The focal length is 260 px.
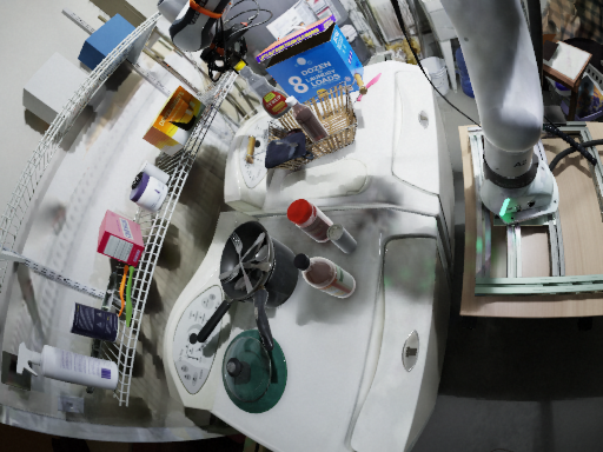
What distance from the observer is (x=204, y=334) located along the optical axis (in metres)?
0.615

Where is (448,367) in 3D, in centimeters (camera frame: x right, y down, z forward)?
(74.5, 72.1, 106.4)

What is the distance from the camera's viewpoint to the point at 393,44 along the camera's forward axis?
179.2 cm

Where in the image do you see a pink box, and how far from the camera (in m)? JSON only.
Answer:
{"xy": [123, 231], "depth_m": 0.603}

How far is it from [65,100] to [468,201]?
4.013ft

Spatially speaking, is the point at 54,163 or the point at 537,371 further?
the point at 537,371

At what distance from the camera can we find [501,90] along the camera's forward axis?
23.7 cm

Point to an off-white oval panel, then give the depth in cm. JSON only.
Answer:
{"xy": [340, 181], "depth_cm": 74.1}

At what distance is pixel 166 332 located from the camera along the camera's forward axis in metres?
0.672

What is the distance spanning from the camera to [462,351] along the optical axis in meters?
1.062

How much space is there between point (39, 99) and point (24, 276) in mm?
533

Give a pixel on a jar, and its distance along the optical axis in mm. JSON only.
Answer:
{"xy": [313, 223], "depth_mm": 627}

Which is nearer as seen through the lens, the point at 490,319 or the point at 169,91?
the point at 169,91

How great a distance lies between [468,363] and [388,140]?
1143 mm

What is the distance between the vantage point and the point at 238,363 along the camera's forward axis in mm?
595

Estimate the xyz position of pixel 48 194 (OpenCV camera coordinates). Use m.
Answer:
(-0.817, -0.101, 0.573)

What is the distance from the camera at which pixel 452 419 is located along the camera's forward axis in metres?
0.916

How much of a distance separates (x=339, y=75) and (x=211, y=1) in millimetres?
637

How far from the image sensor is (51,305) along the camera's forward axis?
545 millimetres

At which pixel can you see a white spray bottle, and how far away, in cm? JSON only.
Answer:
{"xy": [55, 365], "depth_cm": 34.7}
